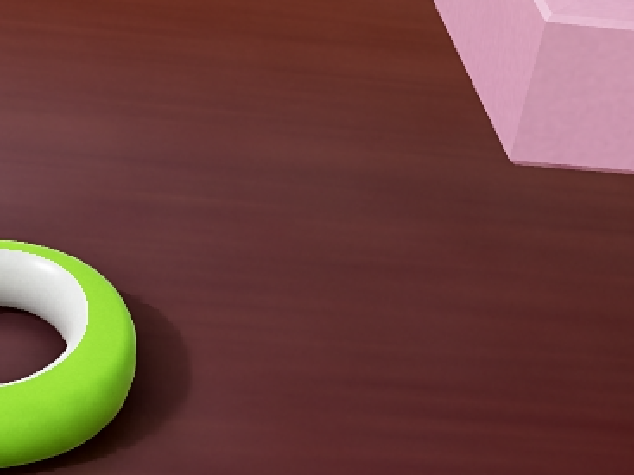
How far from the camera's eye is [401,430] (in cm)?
26.0

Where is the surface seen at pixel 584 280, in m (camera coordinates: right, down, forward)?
(0.038, 0.006, 0.298)

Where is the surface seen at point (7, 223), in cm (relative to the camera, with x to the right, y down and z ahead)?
(-4.1, -0.2, 28.0)

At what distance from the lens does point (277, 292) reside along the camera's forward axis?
0.279 m

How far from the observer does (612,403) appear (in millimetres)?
275

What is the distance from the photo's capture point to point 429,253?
295 mm

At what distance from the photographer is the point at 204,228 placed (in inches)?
11.36

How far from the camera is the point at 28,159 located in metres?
0.294

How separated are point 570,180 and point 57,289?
95mm

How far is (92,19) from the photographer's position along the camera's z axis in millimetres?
331

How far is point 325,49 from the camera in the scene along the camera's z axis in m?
0.339

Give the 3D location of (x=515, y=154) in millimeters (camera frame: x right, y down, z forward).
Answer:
(16, -7, 165)

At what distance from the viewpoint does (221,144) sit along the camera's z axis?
0.308 metres
